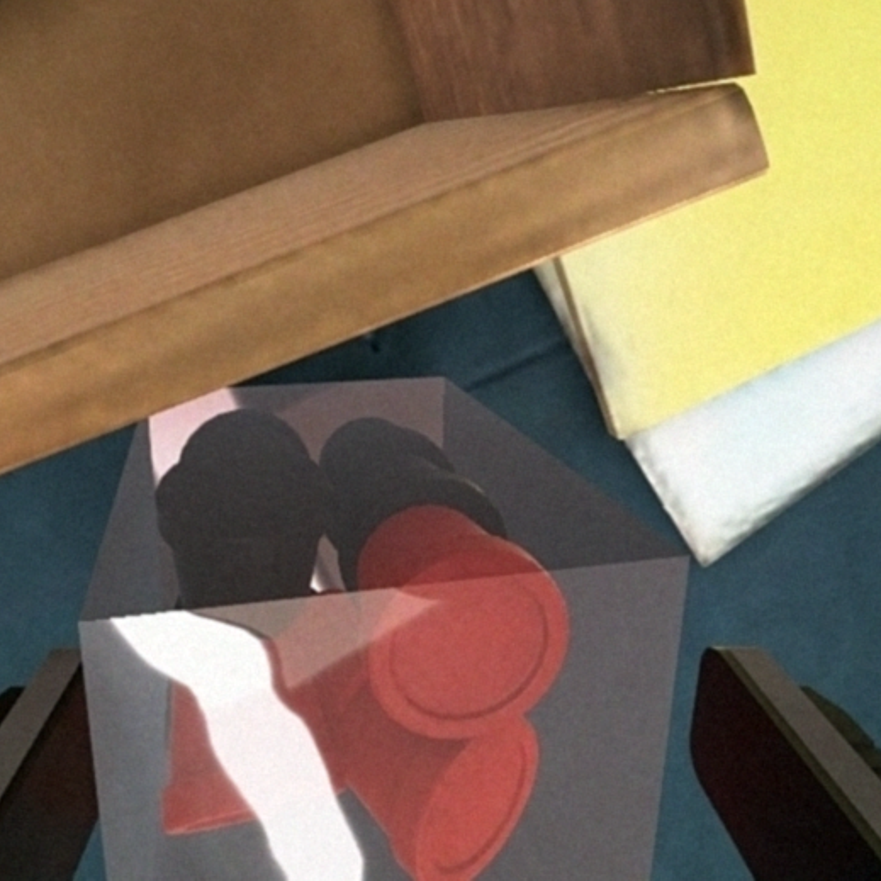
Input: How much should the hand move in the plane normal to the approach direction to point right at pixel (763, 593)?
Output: right 0.126 m; down 0.056 m
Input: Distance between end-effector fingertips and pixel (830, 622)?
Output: 0.210 m
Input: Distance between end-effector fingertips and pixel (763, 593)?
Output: 0.181 m
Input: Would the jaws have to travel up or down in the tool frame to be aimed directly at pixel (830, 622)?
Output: down
